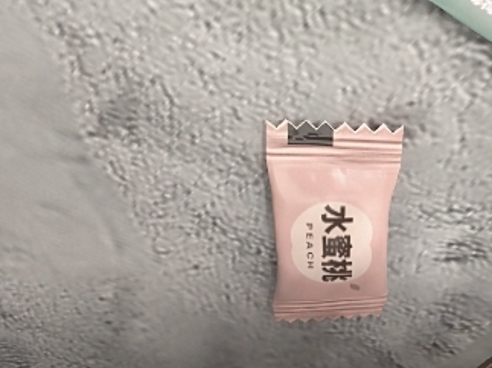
Side to side, the width of the pink small snack packet at pixel x=334, y=244 is about 2.0 centimetres.
The depth at the pink small snack packet at pixel x=334, y=244 is 11.3 centimetres.
